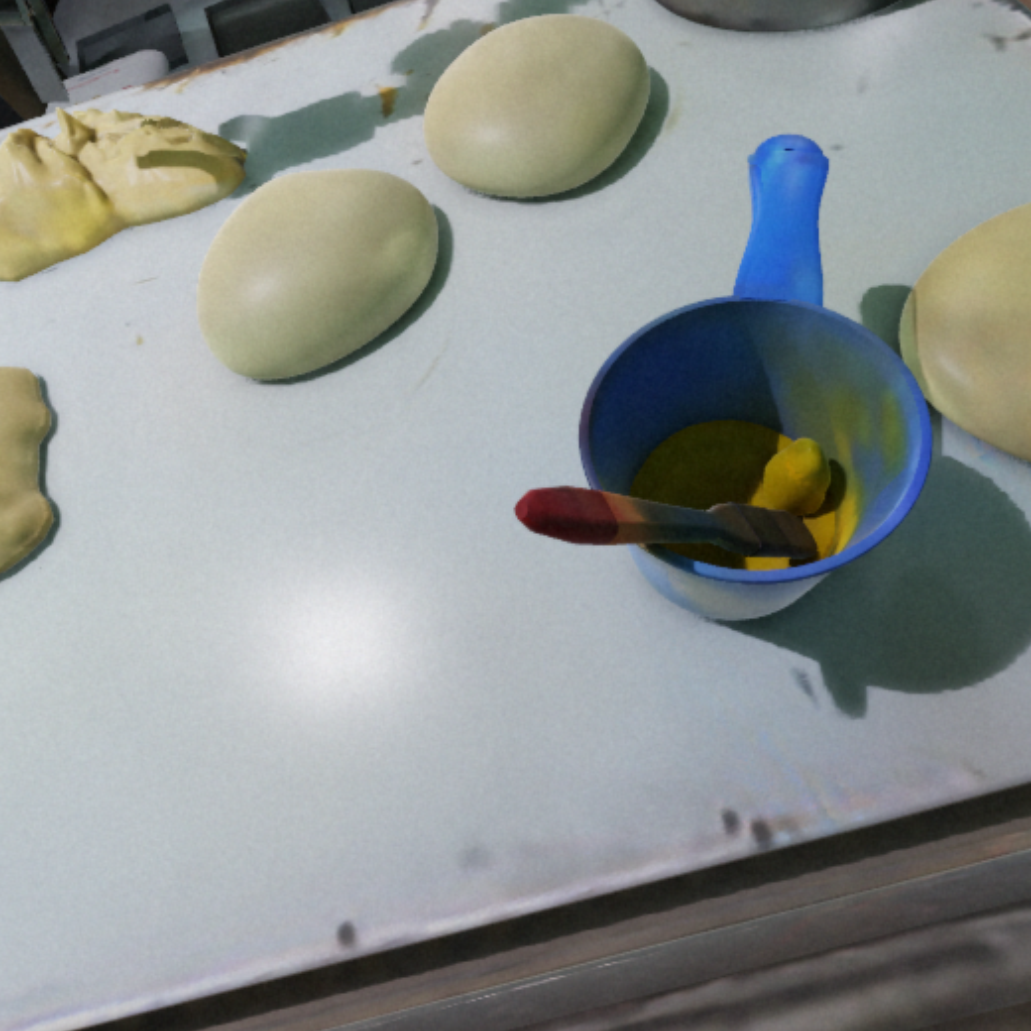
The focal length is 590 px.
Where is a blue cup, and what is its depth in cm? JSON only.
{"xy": [768, 353], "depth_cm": 30.9}
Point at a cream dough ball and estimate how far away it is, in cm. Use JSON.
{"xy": [278, 258], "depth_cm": 44.5}
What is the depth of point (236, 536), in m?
0.422
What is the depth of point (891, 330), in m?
0.408
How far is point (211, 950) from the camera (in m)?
0.314
